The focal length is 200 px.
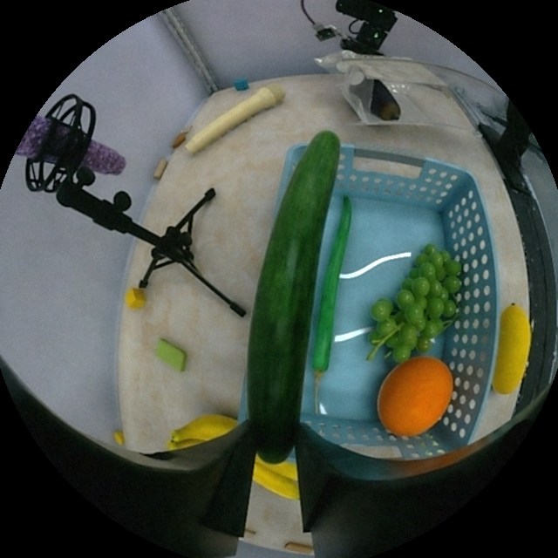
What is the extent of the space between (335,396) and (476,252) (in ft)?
0.706

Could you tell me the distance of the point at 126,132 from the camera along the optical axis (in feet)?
0.821

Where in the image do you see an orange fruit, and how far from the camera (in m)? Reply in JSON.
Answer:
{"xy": [402, 391], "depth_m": 0.131}

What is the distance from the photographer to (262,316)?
89 millimetres

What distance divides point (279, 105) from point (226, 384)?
51.5cm

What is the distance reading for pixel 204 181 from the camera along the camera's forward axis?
30.7 centimetres

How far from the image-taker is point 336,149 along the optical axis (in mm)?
114

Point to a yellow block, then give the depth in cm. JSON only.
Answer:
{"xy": [135, 297], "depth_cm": 26.0}

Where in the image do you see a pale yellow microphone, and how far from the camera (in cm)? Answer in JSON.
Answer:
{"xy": [245, 107], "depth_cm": 29.4}

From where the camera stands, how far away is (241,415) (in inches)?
5.06

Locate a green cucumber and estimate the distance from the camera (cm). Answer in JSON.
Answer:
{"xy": [317, 165], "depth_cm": 10.4}

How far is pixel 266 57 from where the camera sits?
0.326 meters

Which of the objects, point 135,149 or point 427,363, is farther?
point 135,149

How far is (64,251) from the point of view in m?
0.193

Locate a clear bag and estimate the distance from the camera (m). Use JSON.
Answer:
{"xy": [359, 82], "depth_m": 0.182}

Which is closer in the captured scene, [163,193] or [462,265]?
[462,265]

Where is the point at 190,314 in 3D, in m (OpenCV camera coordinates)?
(-0.122, 0.049, 0.258)

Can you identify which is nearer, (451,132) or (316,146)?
(316,146)

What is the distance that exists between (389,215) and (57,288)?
507 mm

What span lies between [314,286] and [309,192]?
0.050 m

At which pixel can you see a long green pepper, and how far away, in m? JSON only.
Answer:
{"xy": [327, 330], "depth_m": 0.193}

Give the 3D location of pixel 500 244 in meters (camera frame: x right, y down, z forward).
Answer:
(0.340, -0.053, 0.170)

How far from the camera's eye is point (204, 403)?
227 mm
